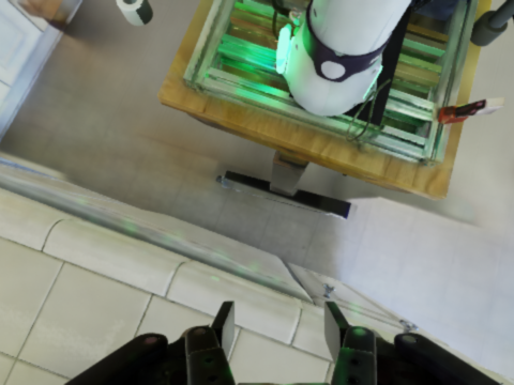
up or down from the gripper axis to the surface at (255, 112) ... up
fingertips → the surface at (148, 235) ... 0.293 m
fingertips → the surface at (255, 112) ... 0.424 m
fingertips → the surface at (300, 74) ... 0.379 m
